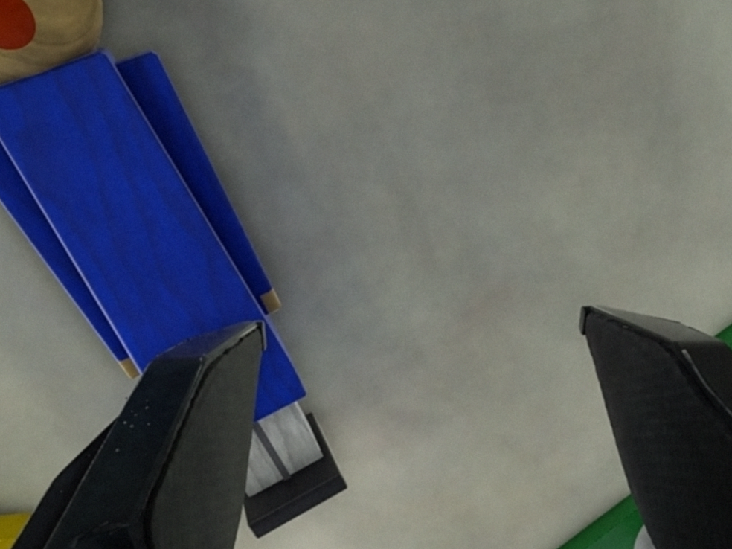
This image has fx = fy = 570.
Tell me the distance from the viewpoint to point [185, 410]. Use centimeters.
6.5 cm
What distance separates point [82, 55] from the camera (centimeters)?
10.7 cm
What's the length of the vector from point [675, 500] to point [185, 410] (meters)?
0.062 m
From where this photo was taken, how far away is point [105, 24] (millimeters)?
125 mm
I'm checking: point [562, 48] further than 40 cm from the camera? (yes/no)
No
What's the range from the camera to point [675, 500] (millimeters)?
69 mm
